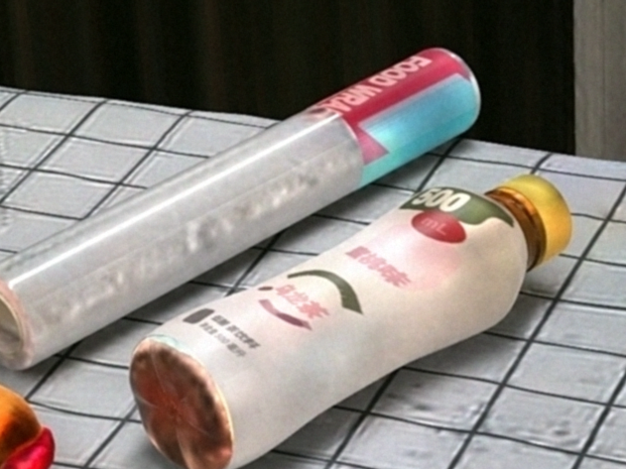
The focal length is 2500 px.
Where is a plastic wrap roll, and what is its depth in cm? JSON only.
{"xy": [236, 191], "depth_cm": 114.4}
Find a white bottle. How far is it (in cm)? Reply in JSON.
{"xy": [201, 404], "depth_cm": 98.2}
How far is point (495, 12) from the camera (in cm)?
170.3
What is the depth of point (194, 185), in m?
1.137
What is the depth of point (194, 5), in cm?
160.0
